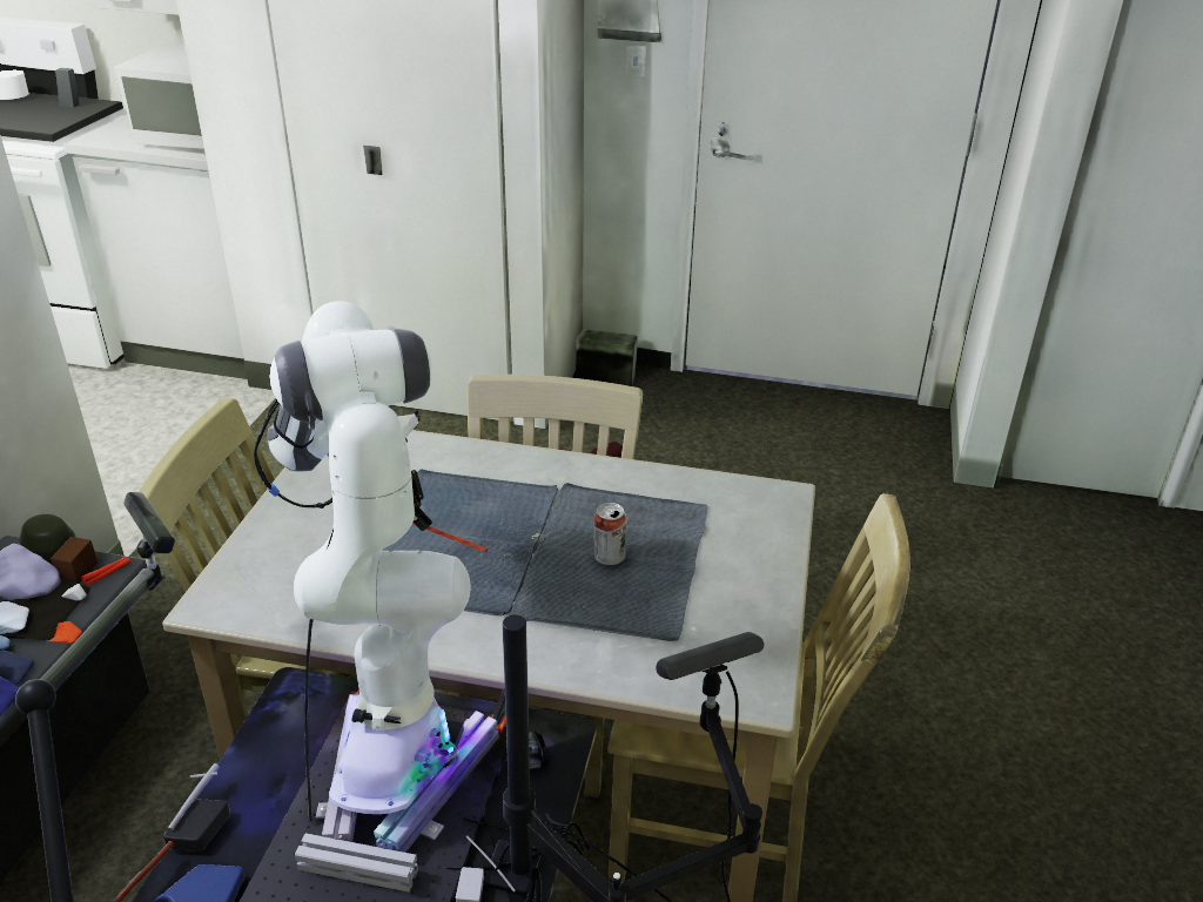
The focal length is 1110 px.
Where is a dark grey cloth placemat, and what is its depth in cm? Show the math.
Position in the image: (638, 581)
Edges: (535, 550), (692, 574)
Span in the image = sqrt((692 - 535)^2 + (574 - 550)^2) = 159 px
True span: about 33.1 cm
Depth = focal length * true span / span in the image = 1110 * 33.1 / 159 = 231.1 cm
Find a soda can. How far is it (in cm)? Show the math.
Position in the image: (609, 539)
Edges: (609, 502), (609, 564)
Span in the image = 564 - 502 = 62 px
True span: about 12.8 cm
Depth = focal length * true span / span in the image = 1110 * 12.8 / 62 = 229.2 cm
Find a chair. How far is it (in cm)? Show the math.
Position in the image: (610, 397)
Edges: (467, 400), (638, 423)
Span in the image = sqrt((638 - 467)^2 + (423 - 400)^2) = 173 px
True span: about 41.7 cm
Depth = focal length * true span / span in the image = 1110 * 41.7 / 173 = 267.6 cm
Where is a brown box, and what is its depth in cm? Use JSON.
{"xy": [78, 564], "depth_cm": 265.1}
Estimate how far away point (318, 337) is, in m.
1.518
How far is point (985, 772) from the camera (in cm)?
280.3
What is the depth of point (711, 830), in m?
2.644
